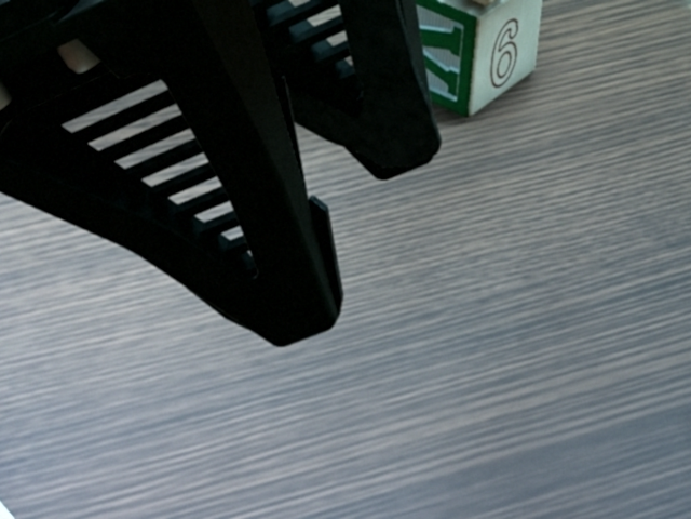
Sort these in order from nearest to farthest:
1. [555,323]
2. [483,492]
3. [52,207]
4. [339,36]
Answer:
[52,207] < [483,492] < [555,323] < [339,36]

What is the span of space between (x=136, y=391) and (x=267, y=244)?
15.0cm

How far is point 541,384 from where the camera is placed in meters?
0.621

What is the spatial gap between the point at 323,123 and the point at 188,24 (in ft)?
0.330

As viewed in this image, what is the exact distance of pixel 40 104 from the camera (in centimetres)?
45.9

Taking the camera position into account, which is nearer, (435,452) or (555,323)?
(435,452)

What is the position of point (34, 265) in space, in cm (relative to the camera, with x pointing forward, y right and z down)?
(64.6, -7.1, 0.1)

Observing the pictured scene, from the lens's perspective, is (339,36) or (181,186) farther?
(339,36)

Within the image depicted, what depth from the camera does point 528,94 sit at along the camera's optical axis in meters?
0.716

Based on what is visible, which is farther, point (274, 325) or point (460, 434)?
point (460, 434)

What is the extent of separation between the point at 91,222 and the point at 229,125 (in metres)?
0.037

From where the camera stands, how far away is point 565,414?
61.3cm

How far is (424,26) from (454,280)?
3.12 inches

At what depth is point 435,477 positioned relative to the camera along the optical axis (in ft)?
1.950

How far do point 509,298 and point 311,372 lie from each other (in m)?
0.054

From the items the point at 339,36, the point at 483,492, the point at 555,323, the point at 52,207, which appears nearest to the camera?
the point at 52,207

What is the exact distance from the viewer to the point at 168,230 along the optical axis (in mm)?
472

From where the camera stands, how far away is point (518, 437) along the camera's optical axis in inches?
23.87

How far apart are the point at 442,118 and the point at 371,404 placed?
4.54 inches

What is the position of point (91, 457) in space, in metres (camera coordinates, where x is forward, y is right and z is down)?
(0.593, -0.053, 0.041)

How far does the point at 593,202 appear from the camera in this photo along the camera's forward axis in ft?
2.227

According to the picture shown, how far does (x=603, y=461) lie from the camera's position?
60.2cm

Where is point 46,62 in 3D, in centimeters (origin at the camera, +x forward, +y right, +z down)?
(45.4, -4.8, -3.2)
